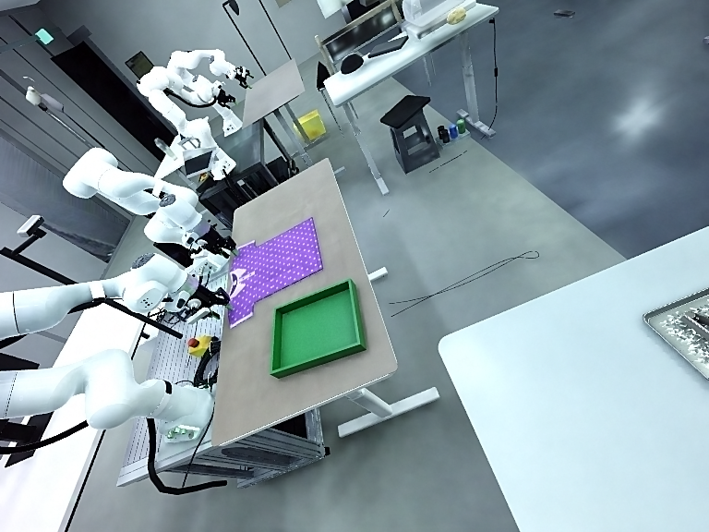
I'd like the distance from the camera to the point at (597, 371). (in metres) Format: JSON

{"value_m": 0.58}

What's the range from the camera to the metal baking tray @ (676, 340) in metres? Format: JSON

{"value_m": 0.56}

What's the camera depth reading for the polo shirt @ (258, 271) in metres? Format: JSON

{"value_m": 1.24}

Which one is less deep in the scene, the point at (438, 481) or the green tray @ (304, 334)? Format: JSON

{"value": "green tray @ (304, 334)"}

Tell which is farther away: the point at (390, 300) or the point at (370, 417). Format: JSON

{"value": "point at (390, 300)"}

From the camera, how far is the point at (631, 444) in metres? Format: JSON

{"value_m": 0.51}

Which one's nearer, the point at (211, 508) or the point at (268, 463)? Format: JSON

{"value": "point at (268, 463)"}

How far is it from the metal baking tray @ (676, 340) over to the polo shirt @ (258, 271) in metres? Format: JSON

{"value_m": 1.22}

